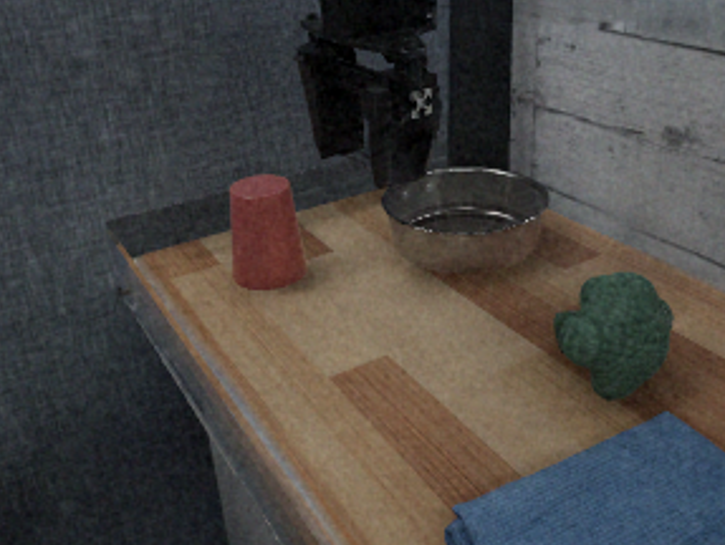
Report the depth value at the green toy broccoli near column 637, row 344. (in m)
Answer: 0.299
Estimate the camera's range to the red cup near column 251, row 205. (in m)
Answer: 0.396
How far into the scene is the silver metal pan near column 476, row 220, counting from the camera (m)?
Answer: 0.473
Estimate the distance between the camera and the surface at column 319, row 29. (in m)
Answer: 0.346
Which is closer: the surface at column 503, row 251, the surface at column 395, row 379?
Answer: surface at column 395, row 379
